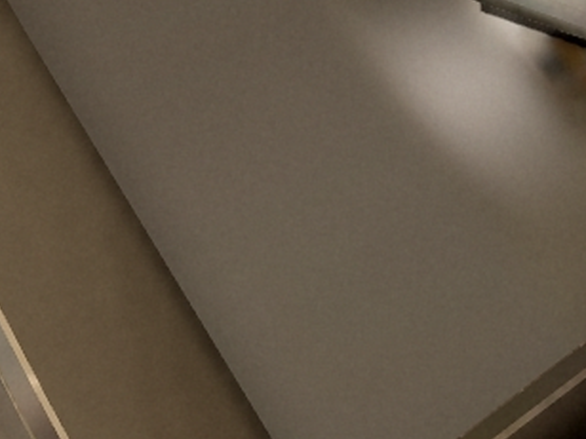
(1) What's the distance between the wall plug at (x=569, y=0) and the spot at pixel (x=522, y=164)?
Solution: Around 2.1 cm
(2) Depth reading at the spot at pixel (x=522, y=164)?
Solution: Around 29.1 cm
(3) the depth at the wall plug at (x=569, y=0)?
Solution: Around 29.0 cm
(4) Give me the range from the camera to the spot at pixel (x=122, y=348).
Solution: Around 26.5 cm
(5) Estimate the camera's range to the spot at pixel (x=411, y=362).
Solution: Around 28.5 cm
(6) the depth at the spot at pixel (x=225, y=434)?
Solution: Around 27.6 cm
